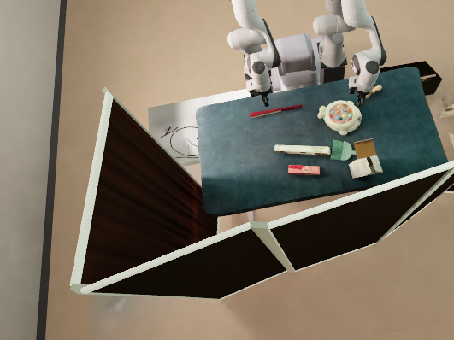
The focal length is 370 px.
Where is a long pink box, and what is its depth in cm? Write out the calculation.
Pixel: (291, 169)
Opposite edges: (288, 169), (319, 170)
Size in the image = √((319 − 288)² + (170 − 169)²) = 31 px
Real size ≈ 18.1 cm
Depth = focal length × real size / size in the image = 370 × 18.1 / 31 = 216.0 cm
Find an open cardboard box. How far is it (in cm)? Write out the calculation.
Pixel: (364, 149)
Opposite edges: (360, 141), (367, 174)
Size in the image = √((367 − 360)² + (174 − 141)²) = 34 px
Real size ≈ 19.3 cm
Depth = focal length × real size / size in the image = 370 × 19.3 / 34 = 210.0 cm
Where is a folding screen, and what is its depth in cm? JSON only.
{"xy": [126, 231], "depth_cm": 138.9}
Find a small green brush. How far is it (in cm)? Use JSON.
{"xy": [341, 149], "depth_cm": 221.1}
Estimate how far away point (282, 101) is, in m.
2.379
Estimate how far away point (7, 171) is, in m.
2.647
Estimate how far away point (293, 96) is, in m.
2.383
